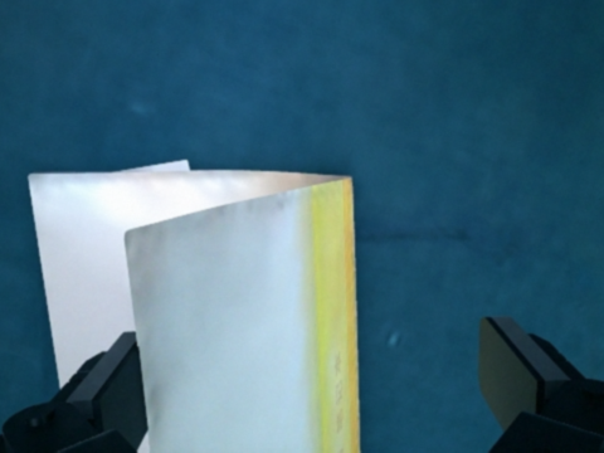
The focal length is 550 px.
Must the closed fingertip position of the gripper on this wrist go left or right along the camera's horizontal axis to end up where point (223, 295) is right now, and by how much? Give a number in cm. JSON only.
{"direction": "left", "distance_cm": 2.8}

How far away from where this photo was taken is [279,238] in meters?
0.20

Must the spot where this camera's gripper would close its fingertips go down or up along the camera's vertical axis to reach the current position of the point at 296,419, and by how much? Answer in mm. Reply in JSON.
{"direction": "down", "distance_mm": 42}

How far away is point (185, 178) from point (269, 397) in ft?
0.37

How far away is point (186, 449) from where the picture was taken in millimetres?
151

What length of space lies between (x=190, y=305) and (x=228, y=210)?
31 mm

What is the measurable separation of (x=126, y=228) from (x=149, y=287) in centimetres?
13.4

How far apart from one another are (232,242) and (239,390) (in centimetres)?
4.8

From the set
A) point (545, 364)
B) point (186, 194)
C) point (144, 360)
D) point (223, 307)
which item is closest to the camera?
point (545, 364)

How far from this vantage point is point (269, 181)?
0.26 m

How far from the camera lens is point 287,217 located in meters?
0.20

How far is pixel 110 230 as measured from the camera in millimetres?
260

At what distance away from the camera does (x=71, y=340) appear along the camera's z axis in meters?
0.27

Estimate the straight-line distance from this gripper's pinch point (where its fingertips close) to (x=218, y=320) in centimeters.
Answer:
3.2

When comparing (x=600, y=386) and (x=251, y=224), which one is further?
(x=251, y=224)

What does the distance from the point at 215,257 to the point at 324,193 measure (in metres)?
0.08

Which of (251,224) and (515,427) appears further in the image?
(251,224)

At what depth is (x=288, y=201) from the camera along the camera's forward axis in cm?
20.0

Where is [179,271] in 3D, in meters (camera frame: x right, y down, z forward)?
(-0.032, 0.012, 0.144)

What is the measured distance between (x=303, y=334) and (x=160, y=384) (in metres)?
0.09

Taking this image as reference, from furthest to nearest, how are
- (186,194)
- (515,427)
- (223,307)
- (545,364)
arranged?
(186,194)
(223,307)
(545,364)
(515,427)

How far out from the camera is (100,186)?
0.26 meters

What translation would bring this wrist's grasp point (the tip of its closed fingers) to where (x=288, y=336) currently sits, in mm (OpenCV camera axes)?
(-10, 8, 54)

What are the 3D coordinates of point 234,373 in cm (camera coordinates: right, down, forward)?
(-2.1, 4.6, 17.1)

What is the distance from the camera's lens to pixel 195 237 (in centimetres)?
15.0

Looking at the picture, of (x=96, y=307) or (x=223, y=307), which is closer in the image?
(x=223, y=307)

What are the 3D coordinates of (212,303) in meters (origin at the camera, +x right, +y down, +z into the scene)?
(-0.026, 0.022, 0.158)
